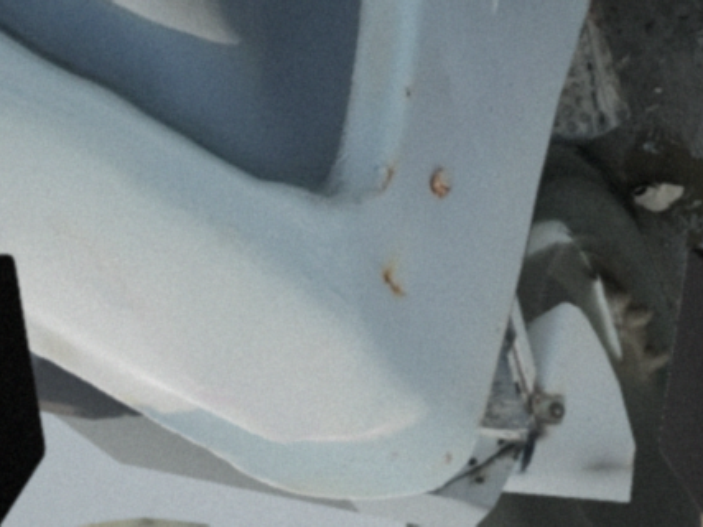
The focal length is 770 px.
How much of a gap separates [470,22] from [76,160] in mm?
193

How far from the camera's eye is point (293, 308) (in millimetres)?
241

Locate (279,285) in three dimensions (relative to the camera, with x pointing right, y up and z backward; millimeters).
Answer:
(-23, -7, -238)

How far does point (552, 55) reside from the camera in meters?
0.400

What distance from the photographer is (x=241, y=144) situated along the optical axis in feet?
0.779

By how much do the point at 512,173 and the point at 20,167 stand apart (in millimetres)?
226

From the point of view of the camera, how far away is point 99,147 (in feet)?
0.715

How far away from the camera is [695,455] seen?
0.235 feet

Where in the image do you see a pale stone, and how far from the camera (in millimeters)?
(647, 193), 1780 millimeters

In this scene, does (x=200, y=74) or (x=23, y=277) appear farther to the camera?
(x=200, y=74)

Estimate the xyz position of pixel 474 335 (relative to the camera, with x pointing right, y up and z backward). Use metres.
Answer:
(0.051, -0.030, -0.321)

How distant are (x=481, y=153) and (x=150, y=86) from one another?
15.3cm

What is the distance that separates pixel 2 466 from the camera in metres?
0.070

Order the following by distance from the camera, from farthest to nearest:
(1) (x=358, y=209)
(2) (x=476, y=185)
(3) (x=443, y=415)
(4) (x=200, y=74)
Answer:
1. (2) (x=476, y=185)
2. (3) (x=443, y=415)
3. (1) (x=358, y=209)
4. (4) (x=200, y=74)

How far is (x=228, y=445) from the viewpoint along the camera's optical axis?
29.0cm

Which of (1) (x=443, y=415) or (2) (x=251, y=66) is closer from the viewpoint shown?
(2) (x=251, y=66)

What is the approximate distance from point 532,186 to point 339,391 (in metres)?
0.181

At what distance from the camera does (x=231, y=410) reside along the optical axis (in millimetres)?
221
